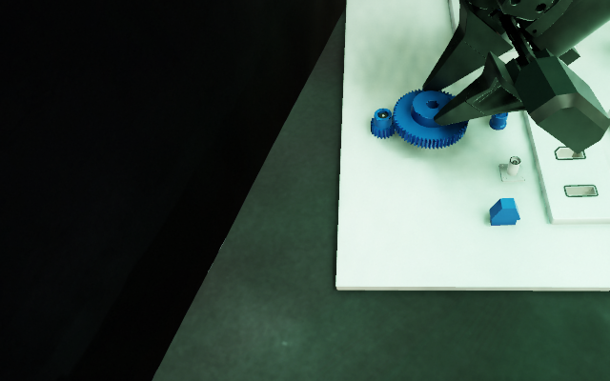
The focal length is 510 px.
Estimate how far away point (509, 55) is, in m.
0.482
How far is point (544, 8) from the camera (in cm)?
30.4
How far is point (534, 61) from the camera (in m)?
0.318
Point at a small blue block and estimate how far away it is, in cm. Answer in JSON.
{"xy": [500, 210], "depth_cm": 37.3}
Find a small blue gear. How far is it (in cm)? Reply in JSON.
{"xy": [386, 127], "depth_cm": 45.1}
